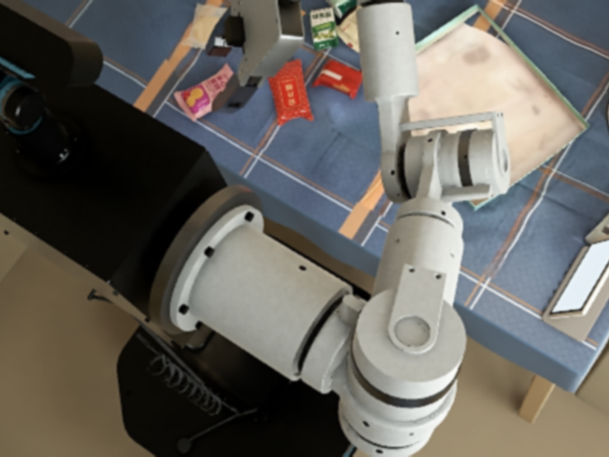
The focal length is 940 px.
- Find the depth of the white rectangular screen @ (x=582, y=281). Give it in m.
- Maybe 1.38 m.
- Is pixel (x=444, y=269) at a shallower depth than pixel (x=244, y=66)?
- yes
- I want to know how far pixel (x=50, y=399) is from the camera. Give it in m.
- Pixel (x=50, y=399) sits about 2.29 m away.
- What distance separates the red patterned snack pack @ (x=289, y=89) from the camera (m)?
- Its depth is about 1.62 m.
